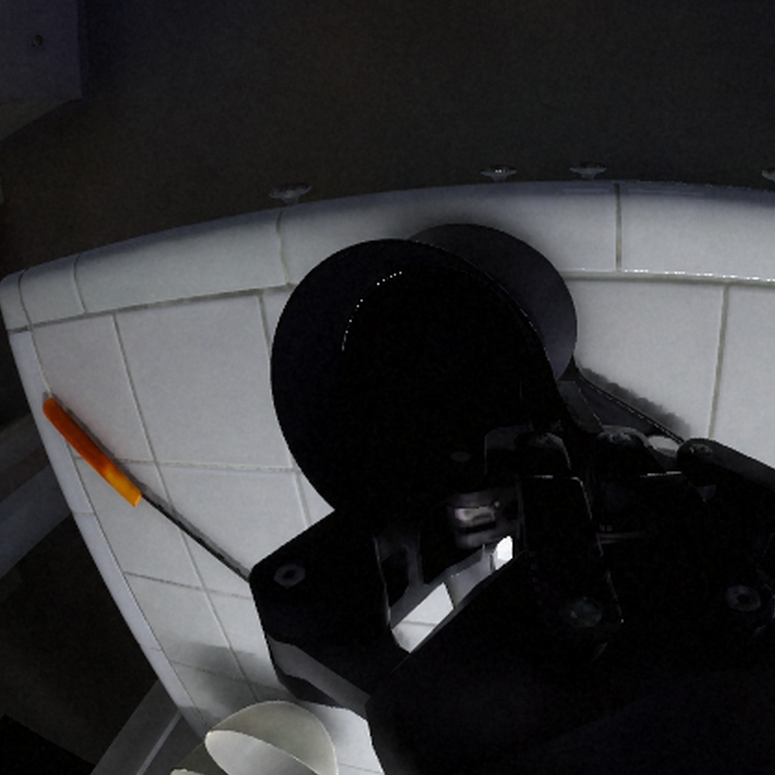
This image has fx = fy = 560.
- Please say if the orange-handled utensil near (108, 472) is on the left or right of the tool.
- Left
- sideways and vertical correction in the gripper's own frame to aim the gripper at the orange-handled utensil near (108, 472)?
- 267 millimeters left and 104 millimeters down
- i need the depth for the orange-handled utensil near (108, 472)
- Approximately 339 millimeters
